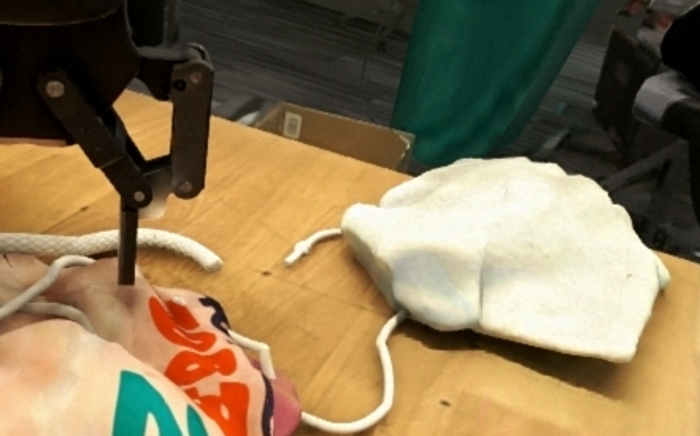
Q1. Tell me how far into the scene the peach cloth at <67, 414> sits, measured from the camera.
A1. Roughly 30.8 cm.

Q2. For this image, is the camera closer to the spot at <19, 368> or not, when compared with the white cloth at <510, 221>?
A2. Yes.

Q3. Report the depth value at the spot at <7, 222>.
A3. Roughly 58.0 cm.

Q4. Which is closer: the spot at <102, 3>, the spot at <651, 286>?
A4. The spot at <102, 3>.

